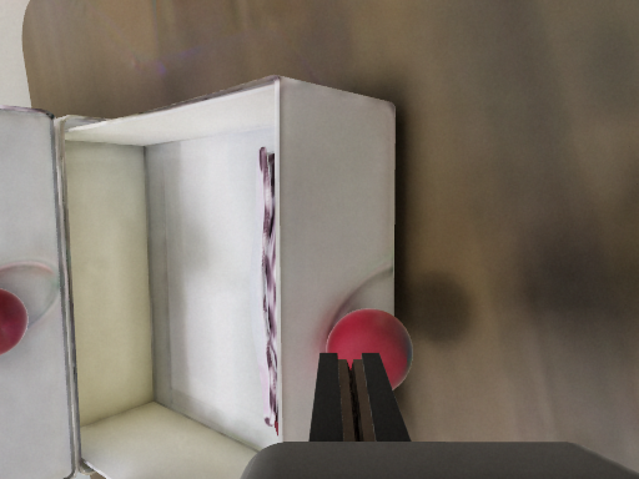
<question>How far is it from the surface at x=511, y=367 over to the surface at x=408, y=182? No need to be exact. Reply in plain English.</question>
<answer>As the crow flies, the surface at x=511, y=367 to the surface at x=408, y=182 is 3 inches.</answer>
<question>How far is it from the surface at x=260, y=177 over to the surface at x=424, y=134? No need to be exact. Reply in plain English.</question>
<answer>As the crow flies, the surface at x=260, y=177 to the surface at x=424, y=134 is 3 inches.</answer>
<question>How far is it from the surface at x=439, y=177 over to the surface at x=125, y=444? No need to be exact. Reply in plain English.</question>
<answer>As the crow flies, the surface at x=439, y=177 to the surface at x=125, y=444 is 9 inches.</answer>
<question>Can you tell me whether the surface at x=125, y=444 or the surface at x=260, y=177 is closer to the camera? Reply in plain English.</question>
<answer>Comparing the surface at x=125, y=444 with the surface at x=260, y=177, the nearer to the camera is the surface at x=260, y=177.</answer>
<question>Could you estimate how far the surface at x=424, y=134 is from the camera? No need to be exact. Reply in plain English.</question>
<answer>Looking through the camera, the surface at x=424, y=134 is about 8 inches away.</answer>
